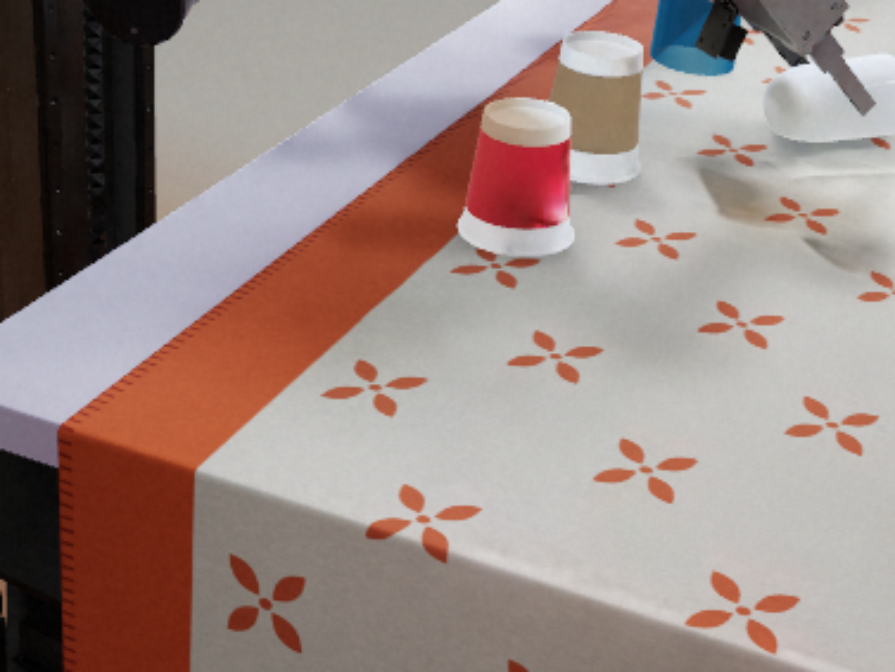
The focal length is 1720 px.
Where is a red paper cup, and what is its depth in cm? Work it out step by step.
Position in the image: (535, 153)
Edges: (516, 97), (516, 255)
Span in the image = 255 - 97 = 158 px
True span: about 10.0 cm
Depth = focal length * true span / span in the image = 1720 * 10.0 / 158 = 108.9 cm
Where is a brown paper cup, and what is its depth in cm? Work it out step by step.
Position in the image: (597, 96)
Edges: (593, 182), (597, 31)
Span in the image = sqrt((597 - 593)^2 + (182 - 31)^2) = 151 px
True span: about 10.5 cm
Depth = focal length * true span / span in the image = 1720 * 10.5 / 151 = 119.6 cm
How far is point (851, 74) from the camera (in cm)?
118.3
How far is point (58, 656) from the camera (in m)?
1.585
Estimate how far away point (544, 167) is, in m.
1.030
